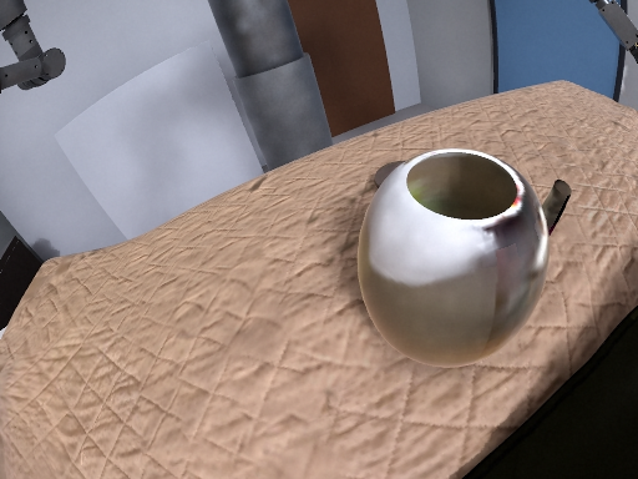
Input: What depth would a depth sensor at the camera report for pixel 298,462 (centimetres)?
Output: 10.2 cm
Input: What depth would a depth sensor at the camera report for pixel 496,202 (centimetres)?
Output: 11.7 cm
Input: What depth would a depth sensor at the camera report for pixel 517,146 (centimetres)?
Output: 22.1 cm
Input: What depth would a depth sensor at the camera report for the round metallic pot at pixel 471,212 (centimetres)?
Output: 13.7 cm
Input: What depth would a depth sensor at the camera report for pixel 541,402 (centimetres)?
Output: 8.8 cm
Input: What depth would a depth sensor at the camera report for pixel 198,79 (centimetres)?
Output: 122.3 cm
